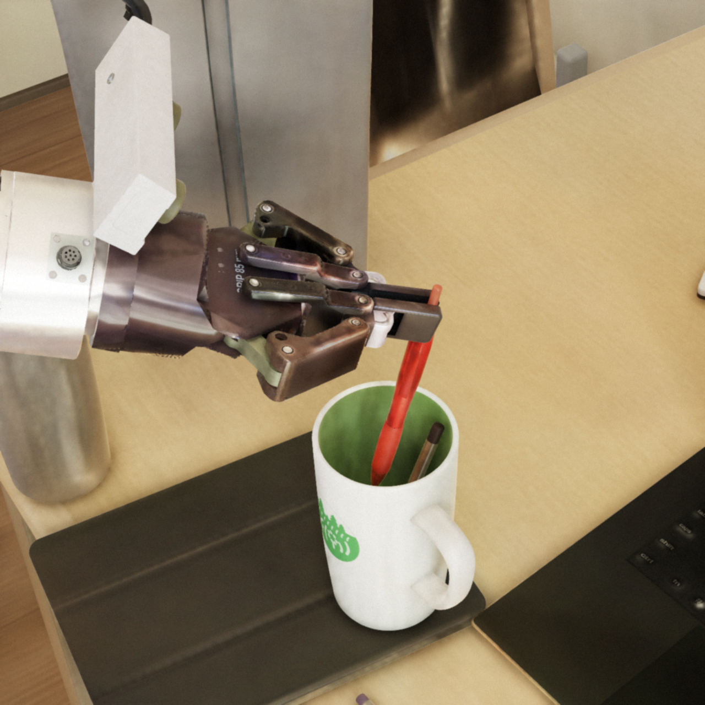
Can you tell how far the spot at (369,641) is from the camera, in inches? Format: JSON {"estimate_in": 36.0}
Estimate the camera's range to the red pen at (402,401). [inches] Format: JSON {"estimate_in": 31.2}
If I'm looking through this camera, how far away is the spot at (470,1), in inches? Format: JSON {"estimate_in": 56.1}
